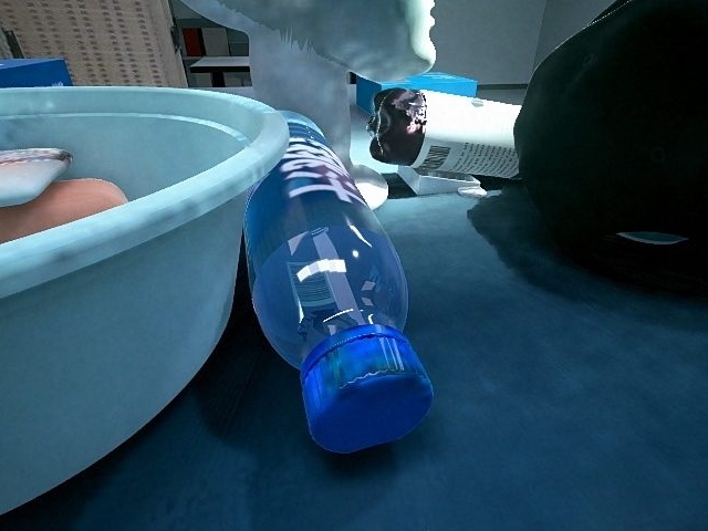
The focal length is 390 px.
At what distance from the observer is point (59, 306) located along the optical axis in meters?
0.090

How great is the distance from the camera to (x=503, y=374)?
0.551 ft

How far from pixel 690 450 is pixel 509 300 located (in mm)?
97

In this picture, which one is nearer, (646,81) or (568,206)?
(646,81)

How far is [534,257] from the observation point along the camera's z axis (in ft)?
0.827

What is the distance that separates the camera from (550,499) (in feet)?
0.405

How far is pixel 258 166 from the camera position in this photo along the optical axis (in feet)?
0.382

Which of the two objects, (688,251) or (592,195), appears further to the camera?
(688,251)

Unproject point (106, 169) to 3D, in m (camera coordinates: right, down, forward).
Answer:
(-0.156, -0.061, 0.256)

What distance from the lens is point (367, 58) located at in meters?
0.268

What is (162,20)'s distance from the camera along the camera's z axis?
87.1 cm

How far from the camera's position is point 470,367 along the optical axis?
17.2cm

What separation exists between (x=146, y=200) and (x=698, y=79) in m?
0.243

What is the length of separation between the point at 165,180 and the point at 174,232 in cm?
16.7

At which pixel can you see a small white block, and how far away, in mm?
(466,186), 348 mm

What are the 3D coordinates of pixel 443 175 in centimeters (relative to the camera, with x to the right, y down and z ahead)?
(8.0, -8.0, 34.8)

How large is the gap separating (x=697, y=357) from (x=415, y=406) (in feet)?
0.481

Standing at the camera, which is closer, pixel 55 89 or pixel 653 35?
pixel 653 35
